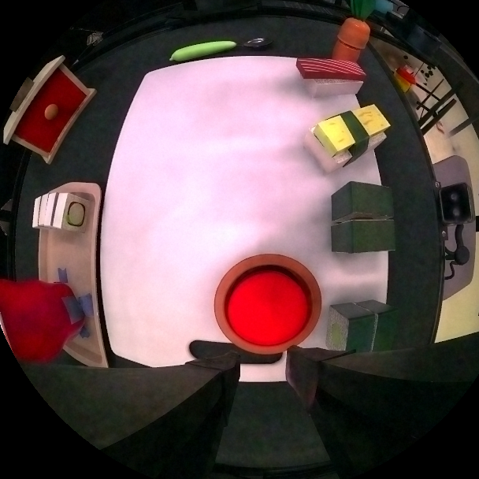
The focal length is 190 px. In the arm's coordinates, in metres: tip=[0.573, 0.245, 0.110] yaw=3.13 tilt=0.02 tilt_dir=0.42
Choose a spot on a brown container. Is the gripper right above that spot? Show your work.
Brown container: pixel (314, 301)
Where the gripper would land: (260, 322)
Offset right in the picture: about 0.033 m
Offset up in the picture: about 0.013 m
Picture right, in the arm's axes = (cos(yaw), sin(yaw)) = (cos(3.13), sin(3.13)) = (-1.000, 0.012)
Picture up, in the arm's axes = (-sin(yaw), cos(yaw)) = (-0.012, -1.000)
Move = offset right * picture right + offset up * picture up = 0.033 * (-1.000, 0.012) + 0.013 * (-0.012, -1.000) = (-0.033, -0.013) m
New position = tip + move = (0.573, 0.245) + (-0.033, -0.013) = (0.540, 0.232) m
Length of the move = sqrt((-0.033)^2 + (-0.013)^2) = 0.035 m
Lined up (within 0.02 m)? 0.035 >= 0.02, so no
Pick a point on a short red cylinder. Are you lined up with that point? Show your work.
Short red cylinder: pixel (276, 311)
Where the gripper would land: (260, 322)
Offset right in the picture: about 0.010 m
Offset up in the picture: about 0.007 m
Picture right, in the arm's axes = (cos(yaw), sin(yaw)) = (cos(3.13), sin(3.13)) = (-1.000, 0.012)
Picture up, in the arm's axes = (-sin(yaw), cos(yaw)) = (-0.012, -1.000)
Move = offset right * picture right + offset up * picture up = 0.010 * (-1.000, 0.012) + 0.007 * (-0.012, -1.000) = (-0.010, -0.007) m
New position = tip + move = (0.573, 0.245) + (-0.010, -0.007) = (0.563, 0.238) m
Length of the move = sqrt((-0.010)^2 + (-0.007)^2) = 0.012 m
Lined up (within 0.02 m)? 0.012 < 0.02, so yes
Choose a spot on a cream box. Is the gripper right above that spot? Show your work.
Cream box: pixel (76, 110)
Where the gripper would land: (260, 322)
Offset right in the picture: about -0.300 m
Offset up in the picture: about 0.258 m
Picture right, in the arm's axes = (cos(yaw), sin(yaw)) = (cos(3.13), sin(3.13)) = (-1.000, 0.012)
Picture up, in the arm's axes = (-sin(yaw), cos(yaw)) = (-0.012, -1.000)
Move = offset right * picture right + offset up * picture up = -0.300 * (-1.000, 0.012) + 0.258 * (-0.012, -1.000) = (0.297, -0.262) m
New position = tip + move = (0.573, 0.245) + (0.297, -0.262) = (0.870, -0.017) m
Length of the move = sqrt(0.297^2 + (-0.262)^2) = 0.396 m
Lined up (within 0.02 m)? 0.396 >= 0.02, so no
